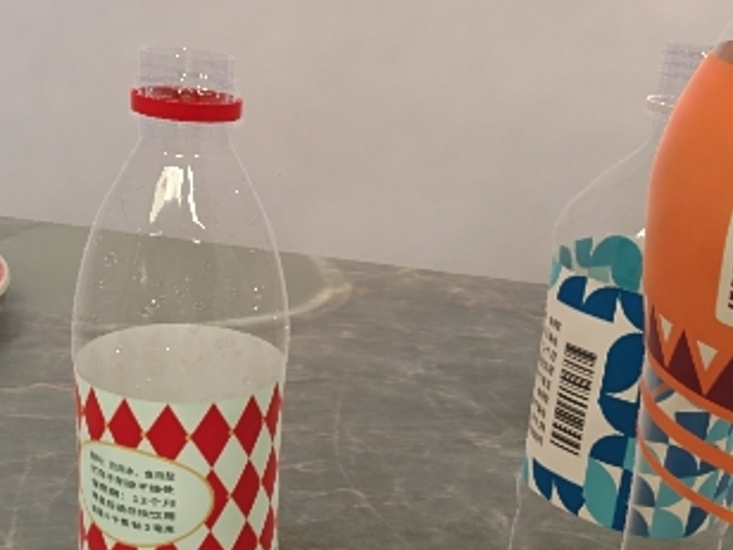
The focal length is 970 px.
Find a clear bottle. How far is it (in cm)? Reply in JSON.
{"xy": [174, 236], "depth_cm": 24.5}
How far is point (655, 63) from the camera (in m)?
0.67
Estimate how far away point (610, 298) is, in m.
0.25
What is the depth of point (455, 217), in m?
0.71
